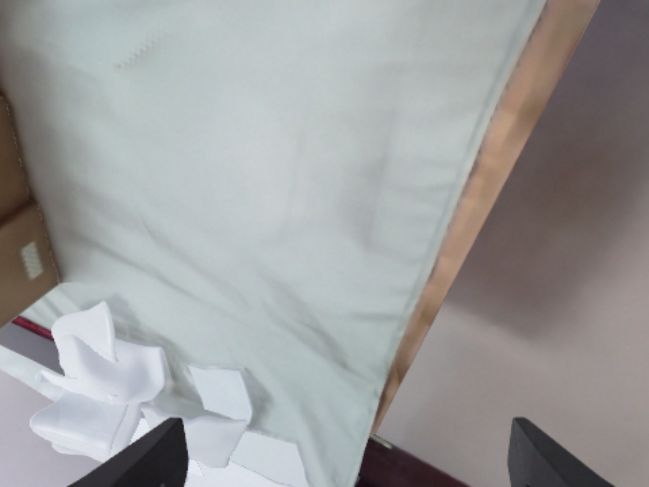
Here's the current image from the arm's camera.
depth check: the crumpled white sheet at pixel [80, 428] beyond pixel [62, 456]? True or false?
false
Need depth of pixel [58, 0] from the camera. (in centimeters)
approximately 41.6 cm
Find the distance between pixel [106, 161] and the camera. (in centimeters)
approximately 49.5 cm
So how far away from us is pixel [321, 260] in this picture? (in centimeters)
approximately 44.4 cm
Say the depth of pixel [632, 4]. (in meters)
approximately 0.694 m
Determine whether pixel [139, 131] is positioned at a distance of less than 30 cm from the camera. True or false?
false
